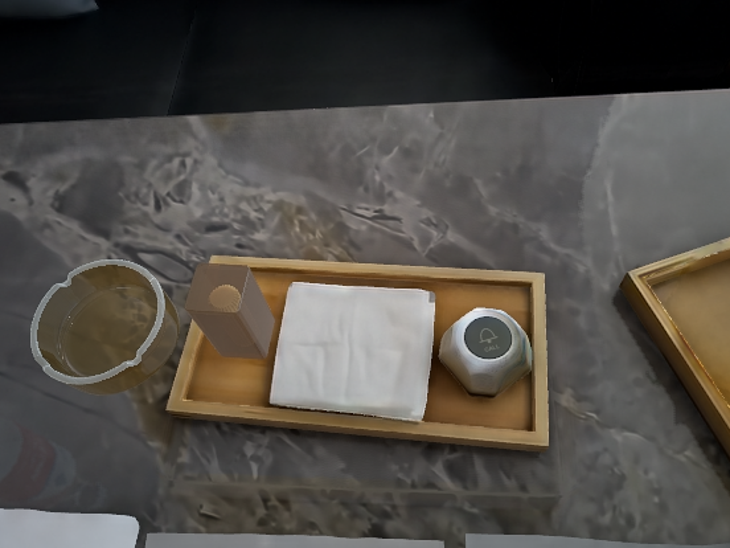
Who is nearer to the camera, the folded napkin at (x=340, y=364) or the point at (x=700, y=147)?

The folded napkin at (x=340, y=364)

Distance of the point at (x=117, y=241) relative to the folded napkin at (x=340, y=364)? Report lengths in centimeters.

26.0 centimeters

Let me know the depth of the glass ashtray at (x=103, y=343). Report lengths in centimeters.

48.9 centimeters

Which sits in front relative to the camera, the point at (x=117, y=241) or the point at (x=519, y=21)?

The point at (x=117, y=241)

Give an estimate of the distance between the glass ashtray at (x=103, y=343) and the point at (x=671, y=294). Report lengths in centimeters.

45.7 centimeters

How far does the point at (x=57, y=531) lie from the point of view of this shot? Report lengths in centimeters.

42.8 centimeters

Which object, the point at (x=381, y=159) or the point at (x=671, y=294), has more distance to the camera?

The point at (x=381, y=159)

